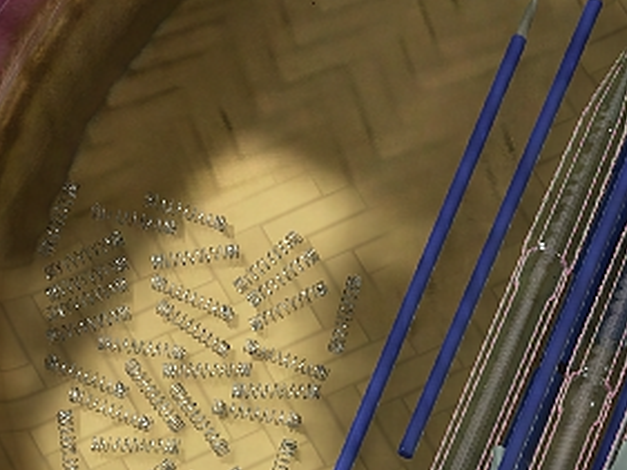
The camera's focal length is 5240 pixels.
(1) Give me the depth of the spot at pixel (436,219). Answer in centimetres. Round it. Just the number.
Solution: 104
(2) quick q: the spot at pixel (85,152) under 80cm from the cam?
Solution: no
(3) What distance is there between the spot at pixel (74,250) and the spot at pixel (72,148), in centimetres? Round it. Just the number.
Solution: 2
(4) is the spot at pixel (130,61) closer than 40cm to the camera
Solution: no
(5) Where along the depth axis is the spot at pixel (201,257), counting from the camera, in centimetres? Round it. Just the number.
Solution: 103
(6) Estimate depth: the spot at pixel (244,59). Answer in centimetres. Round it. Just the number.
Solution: 105
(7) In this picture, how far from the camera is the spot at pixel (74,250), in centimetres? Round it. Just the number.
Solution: 103
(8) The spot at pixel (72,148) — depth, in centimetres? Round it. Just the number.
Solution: 105
